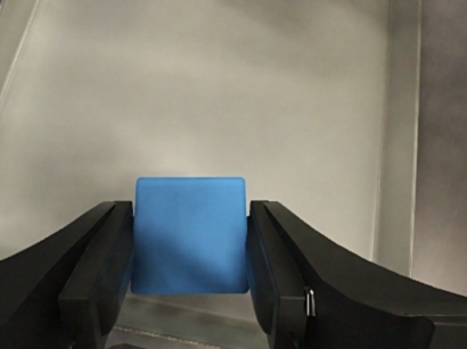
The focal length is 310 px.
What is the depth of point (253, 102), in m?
0.192
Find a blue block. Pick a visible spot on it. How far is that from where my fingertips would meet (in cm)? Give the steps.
Where the fingertips would meet: at (191, 225), depth ≈ 11.5 cm
Blue block: at (205, 224), depth ≈ 10.0 cm
Ahead = object depth - fingertip depth = 10.0 - 11.5 = -1.5 cm
Right of the fingertips ≈ 0.5 cm
Down from the fingertips ≈ -0.3 cm
Total distance = √(ahead² + right² + down²) = √((-1.5)² + 0.5² + (-0.3)²) = 1.6 cm
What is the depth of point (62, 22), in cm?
20.0
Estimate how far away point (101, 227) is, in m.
0.094
